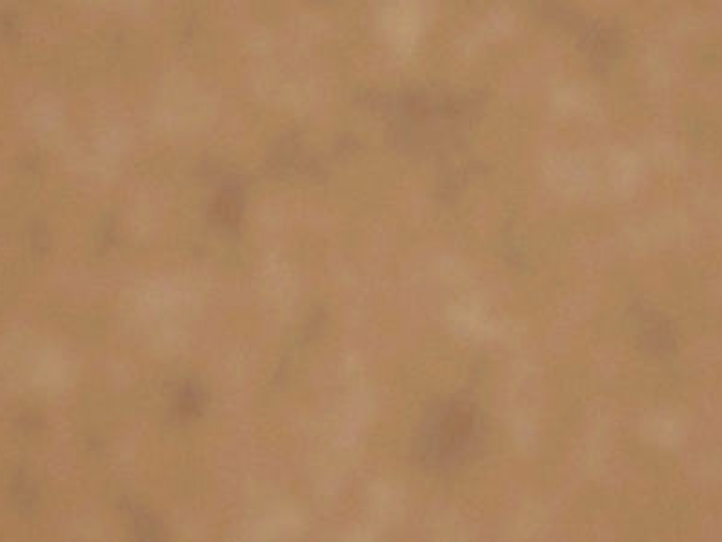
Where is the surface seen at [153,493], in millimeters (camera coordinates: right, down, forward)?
(-13, 14, 95)

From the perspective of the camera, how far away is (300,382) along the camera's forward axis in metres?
0.096

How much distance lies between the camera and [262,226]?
3.80 inches

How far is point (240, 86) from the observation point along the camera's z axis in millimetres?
96

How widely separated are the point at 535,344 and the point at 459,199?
0.011 m

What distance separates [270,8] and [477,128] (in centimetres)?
1.6

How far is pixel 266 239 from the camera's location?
0.317 ft

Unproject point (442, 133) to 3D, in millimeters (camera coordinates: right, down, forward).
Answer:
(5, -9, 96)

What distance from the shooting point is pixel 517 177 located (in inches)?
3.77

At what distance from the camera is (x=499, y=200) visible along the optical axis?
9.6 cm

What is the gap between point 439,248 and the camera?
9.6 centimetres

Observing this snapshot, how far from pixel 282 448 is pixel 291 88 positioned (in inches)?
0.92

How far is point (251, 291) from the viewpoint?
9.6 centimetres

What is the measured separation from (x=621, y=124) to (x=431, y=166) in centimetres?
1.3

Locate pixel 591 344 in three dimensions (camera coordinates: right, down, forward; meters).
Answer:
(0.015, 0.005, 0.094)

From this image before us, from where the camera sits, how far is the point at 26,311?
9.5 cm
